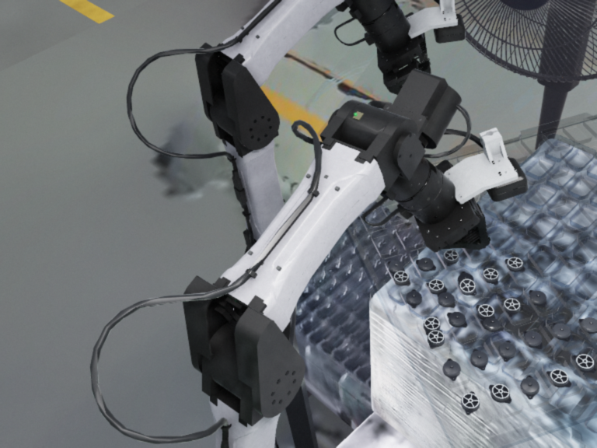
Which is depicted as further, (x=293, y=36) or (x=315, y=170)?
(x=293, y=36)

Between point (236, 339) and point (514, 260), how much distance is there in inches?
16.11

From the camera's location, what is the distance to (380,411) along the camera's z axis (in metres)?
0.997

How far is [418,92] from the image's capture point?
0.714 m

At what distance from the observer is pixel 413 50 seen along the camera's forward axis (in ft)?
3.174

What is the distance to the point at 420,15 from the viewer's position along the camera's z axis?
39.07 inches

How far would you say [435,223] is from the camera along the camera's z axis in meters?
0.779

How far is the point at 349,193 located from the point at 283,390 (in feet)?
0.630

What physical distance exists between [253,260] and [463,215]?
26.9 centimetres

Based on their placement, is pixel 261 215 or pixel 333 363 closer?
pixel 261 215

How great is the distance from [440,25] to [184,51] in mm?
361

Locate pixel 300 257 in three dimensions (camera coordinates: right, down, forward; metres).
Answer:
(0.002, 0.030, 0.609)

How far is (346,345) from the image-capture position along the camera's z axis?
145.7 cm

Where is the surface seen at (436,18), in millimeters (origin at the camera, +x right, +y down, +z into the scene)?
(195, -291, 973)

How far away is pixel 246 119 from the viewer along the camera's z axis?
0.880 metres

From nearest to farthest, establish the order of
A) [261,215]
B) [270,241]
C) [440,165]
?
[270,241], [440,165], [261,215]

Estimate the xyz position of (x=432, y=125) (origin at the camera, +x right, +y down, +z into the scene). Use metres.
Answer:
(0.141, -0.104, 0.724)

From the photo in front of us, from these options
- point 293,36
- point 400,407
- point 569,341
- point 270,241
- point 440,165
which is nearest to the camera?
point 270,241

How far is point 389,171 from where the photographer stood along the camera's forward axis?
2.177ft

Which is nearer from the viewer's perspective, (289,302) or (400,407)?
(289,302)

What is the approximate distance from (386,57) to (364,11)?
0.077 m

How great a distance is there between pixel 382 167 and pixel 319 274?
3.190 ft

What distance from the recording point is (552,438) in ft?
2.354
